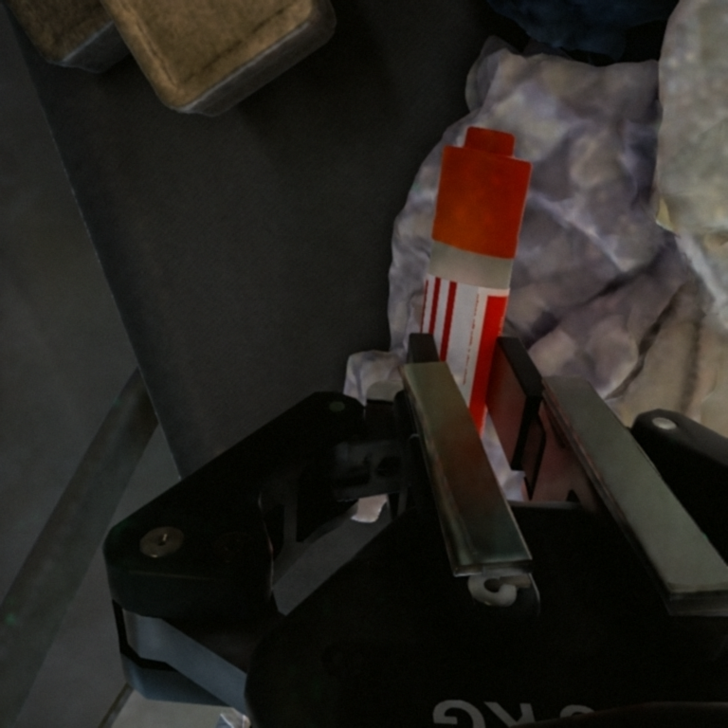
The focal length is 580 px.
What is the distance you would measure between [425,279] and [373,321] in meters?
0.042

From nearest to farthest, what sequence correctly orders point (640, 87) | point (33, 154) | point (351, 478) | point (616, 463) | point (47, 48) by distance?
point (616, 463), point (351, 478), point (640, 87), point (47, 48), point (33, 154)

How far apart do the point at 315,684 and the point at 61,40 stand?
201mm

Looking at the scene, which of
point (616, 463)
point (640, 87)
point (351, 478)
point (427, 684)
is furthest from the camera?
point (640, 87)

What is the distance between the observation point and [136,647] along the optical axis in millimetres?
84

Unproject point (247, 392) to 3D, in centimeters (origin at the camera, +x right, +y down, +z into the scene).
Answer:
(-5.0, 1.2, 24.8)

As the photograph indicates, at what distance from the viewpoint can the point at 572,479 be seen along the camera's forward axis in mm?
103

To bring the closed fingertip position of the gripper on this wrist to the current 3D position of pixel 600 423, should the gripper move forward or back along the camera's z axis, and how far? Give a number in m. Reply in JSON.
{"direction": "back", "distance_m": 0.069}

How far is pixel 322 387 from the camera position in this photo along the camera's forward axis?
0.801 ft

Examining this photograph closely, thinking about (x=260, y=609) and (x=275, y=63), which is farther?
(x=275, y=63)

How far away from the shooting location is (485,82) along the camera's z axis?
170 millimetres

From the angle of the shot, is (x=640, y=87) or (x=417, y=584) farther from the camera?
(x=640, y=87)

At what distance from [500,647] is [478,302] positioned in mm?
103

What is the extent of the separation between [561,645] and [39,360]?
17.37 inches

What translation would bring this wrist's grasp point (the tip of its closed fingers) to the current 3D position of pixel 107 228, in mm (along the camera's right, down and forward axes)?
(-131, -54, 57)

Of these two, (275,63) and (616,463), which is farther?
(275,63)

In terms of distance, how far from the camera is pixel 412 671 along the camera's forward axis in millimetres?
69

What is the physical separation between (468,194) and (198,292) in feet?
0.421

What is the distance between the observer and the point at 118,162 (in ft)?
0.714

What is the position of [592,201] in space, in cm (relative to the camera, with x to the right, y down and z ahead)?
(6.5, -4.6, 16.4)

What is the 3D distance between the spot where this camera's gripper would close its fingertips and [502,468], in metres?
0.058

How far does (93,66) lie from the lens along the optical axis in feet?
0.653

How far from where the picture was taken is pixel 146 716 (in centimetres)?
43.9

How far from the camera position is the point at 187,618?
3.17 inches

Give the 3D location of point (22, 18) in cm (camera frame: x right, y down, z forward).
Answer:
(-10.7, -10.8, 18.0)

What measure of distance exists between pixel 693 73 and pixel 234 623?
5.36 inches

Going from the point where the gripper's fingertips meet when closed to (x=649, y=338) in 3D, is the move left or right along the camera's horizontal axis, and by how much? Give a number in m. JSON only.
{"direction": "right", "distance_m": 0.063}
